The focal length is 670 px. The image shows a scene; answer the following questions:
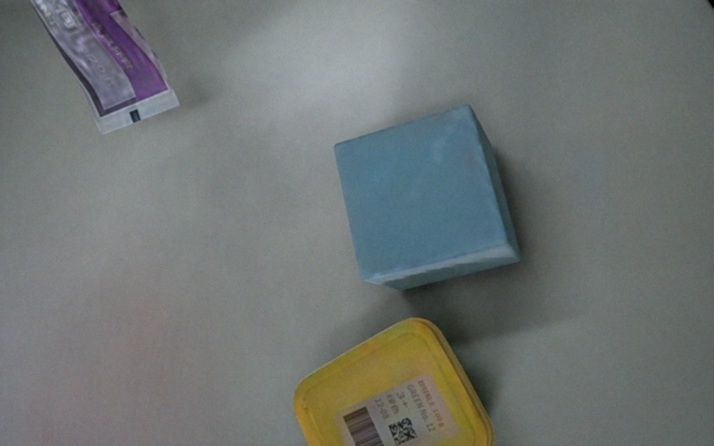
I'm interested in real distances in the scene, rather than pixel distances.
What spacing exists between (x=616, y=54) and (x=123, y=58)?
267mm

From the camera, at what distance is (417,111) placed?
394 mm

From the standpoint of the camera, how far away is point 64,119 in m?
0.483

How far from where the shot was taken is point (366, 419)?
1.030ft

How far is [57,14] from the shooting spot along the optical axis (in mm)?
344

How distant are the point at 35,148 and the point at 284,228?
0.701 ft

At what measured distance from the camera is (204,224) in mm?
429

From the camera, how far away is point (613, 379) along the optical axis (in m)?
0.335

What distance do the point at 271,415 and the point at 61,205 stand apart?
0.711ft

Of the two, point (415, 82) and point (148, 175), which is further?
point (148, 175)

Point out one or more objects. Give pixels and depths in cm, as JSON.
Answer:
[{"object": "purple toothpaste tube", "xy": [139, 94], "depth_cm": 36.8}, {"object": "light blue cube", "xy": [426, 204], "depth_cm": 31.0}]

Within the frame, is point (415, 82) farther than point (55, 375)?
No

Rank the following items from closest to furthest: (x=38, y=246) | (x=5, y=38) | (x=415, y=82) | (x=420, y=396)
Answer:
(x=420, y=396)
(x=415, y=82)
(x=38, y=246)
(x=5, y=38)

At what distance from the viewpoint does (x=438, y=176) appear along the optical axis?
31.0cm

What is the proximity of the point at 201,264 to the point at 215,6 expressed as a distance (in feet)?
0.581

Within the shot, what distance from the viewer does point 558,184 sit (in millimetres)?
360

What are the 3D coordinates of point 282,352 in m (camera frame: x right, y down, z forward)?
(-0.044, 0.077, 0.396)

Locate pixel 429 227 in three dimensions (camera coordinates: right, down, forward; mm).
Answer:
(33, 2, 308)
